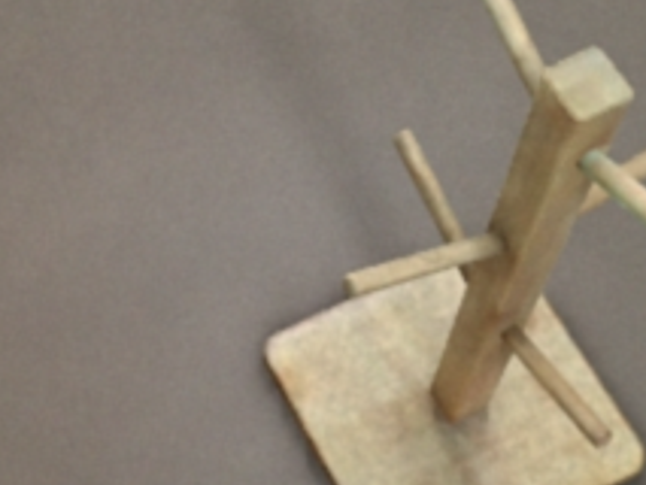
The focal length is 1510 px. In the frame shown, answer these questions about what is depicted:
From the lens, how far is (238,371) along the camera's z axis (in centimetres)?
86.9

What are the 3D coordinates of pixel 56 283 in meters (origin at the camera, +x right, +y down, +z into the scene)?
(-0.158, 0.024, 0.887)

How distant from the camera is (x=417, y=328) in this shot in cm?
87.4

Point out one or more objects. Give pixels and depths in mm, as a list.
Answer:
- wooden mug tree (441, 431): 847 mm

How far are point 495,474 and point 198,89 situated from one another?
0.304 meters

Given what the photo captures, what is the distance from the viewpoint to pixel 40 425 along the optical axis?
2.778 feet

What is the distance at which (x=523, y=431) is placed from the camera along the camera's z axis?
851 mm

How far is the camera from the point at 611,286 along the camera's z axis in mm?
909

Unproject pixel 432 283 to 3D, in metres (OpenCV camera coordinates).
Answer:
(0.062, 0.024, 0.887)

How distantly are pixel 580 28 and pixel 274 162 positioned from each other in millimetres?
220

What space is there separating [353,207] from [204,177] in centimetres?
9.2

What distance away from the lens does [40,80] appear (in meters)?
0.948

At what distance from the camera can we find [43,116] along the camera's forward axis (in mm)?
937

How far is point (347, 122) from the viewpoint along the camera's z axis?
948 mm
